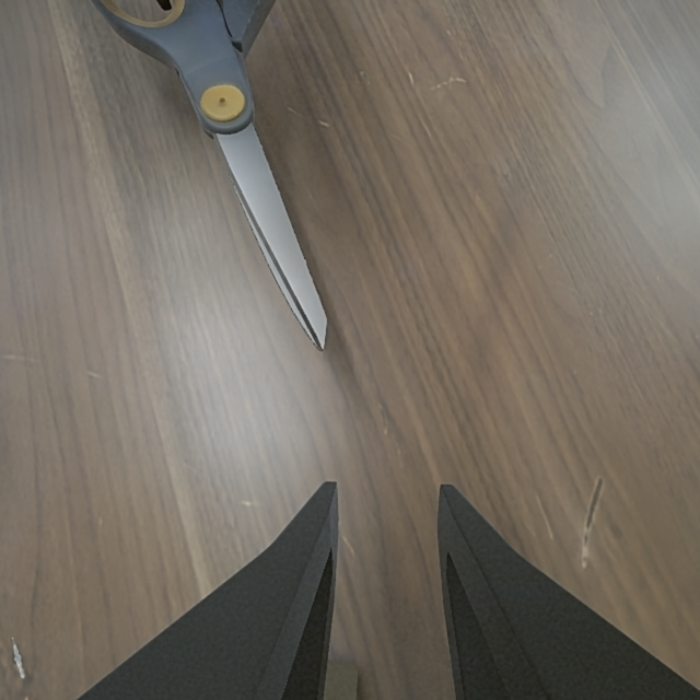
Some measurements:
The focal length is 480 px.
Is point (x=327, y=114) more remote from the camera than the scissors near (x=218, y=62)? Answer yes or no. Yes
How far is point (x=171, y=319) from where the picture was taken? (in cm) 21.8 cm
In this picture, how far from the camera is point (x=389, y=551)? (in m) 0.202 m
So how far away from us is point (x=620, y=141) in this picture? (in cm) 24.7 cm
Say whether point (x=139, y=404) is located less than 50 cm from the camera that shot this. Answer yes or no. Yes
